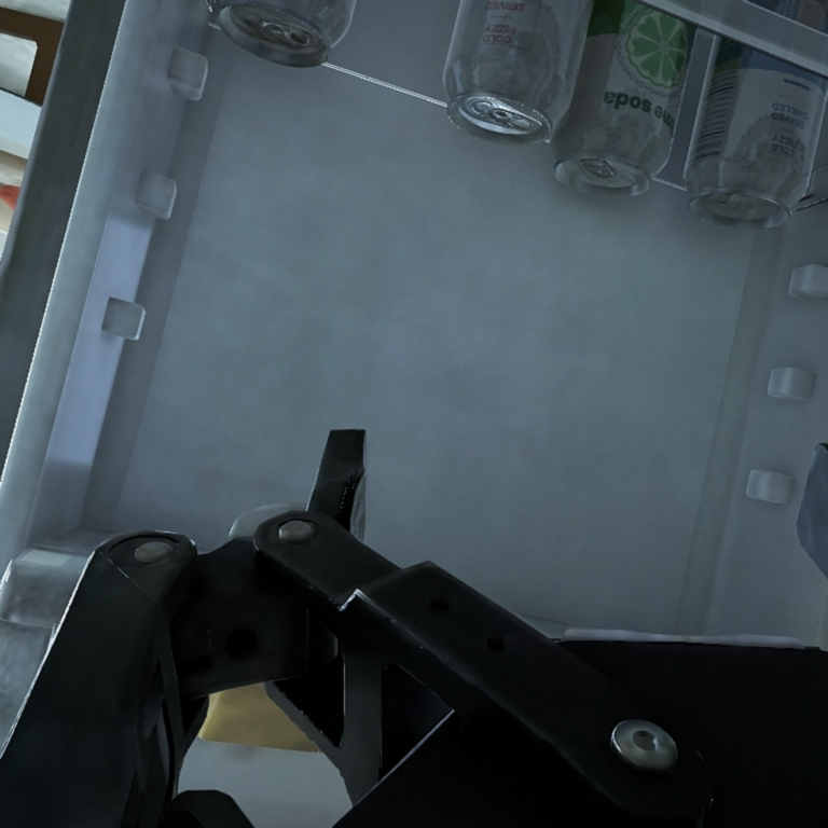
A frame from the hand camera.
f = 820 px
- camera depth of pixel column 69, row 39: 37.9 cm
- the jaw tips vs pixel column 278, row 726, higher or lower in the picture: higher
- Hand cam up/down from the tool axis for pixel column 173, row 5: up
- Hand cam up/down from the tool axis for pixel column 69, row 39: up
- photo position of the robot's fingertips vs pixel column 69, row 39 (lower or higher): lower
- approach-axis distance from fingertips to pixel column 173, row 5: 25.0 cm
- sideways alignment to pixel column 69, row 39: left 19.5 cm
